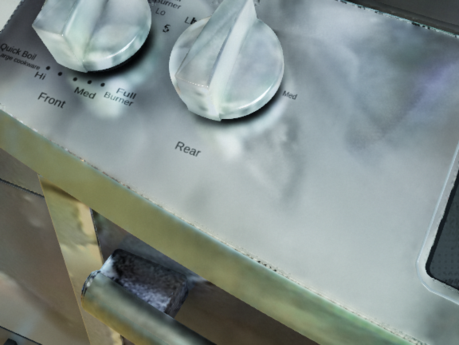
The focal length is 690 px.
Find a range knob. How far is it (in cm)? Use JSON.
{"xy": [211, 70], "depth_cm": 28.0}
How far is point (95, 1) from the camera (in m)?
0.309
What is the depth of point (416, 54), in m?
0.320
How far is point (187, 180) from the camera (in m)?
0.302
